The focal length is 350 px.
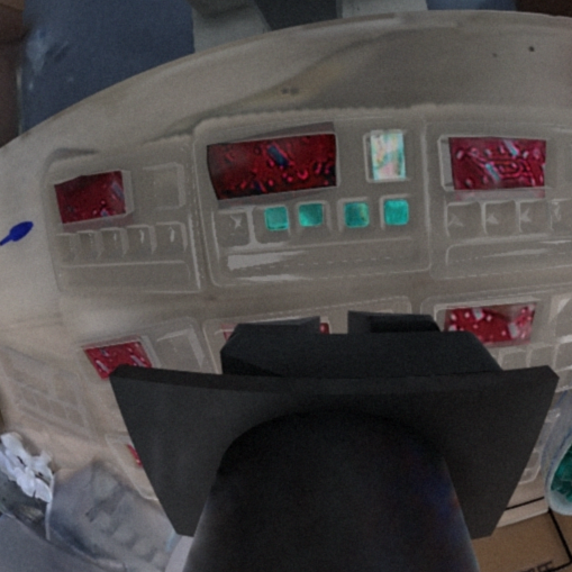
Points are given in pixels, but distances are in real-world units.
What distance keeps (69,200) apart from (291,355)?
0.816 feet

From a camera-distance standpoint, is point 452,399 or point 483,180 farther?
point 483,180

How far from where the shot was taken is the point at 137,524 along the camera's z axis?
34.0 centimetres

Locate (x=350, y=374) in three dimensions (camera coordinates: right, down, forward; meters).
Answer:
(0.014, 0.021, 0.079)

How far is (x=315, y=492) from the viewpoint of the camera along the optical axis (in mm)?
48

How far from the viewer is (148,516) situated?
35.6 centimetres

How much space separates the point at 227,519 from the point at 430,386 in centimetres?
4.6

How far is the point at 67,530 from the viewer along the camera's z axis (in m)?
0.305

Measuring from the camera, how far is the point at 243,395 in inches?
2.72

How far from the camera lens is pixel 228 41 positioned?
604 mm

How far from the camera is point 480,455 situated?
68 millimetres

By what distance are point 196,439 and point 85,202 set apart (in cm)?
23.7

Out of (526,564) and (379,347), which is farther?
(526,564)

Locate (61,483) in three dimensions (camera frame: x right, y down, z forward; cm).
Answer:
(-32.0, 27.4, 37.0)

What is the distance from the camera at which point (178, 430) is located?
0.076m

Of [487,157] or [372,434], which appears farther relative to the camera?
[487,157]

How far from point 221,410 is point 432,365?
0.048m
